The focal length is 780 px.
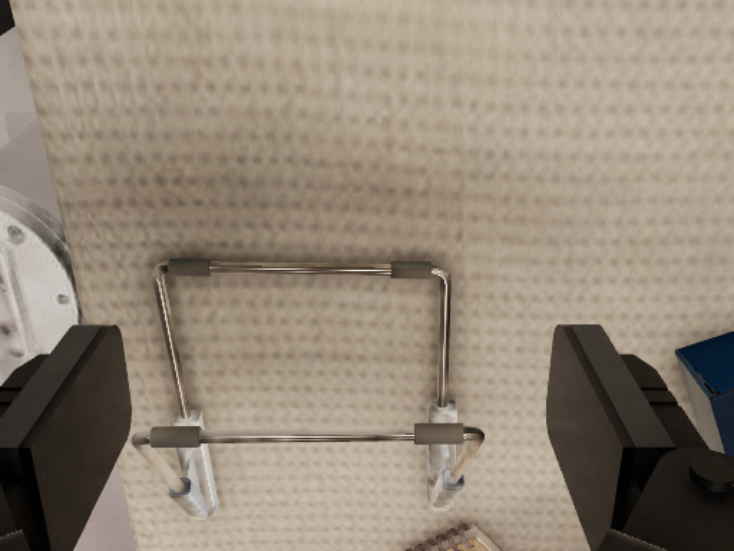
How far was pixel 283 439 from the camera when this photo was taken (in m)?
0.325

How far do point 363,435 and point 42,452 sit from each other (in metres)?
0.230

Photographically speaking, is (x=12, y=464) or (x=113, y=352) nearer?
(x=12, y=464)

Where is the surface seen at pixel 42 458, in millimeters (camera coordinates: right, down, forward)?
(-42, 24, 101)

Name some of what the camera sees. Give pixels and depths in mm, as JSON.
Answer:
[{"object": "silver folding metal stand", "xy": [192, 457], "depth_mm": 444}]

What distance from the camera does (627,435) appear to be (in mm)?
100

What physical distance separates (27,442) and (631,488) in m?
0.076

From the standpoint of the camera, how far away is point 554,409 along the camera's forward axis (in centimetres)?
13.3

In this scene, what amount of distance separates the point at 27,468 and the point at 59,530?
13mm

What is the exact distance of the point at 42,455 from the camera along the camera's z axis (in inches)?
3.98

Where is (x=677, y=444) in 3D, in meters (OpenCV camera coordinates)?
(0.042, 0.023, 0.105)

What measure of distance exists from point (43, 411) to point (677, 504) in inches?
3.16

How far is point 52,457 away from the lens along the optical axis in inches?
4.11

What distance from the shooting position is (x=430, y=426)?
32.3cm

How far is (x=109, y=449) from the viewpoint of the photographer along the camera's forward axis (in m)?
0.127

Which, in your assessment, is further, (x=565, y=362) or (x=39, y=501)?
(x=565, y=362)

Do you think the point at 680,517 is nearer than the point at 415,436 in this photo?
Yes

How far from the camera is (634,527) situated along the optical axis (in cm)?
8.3
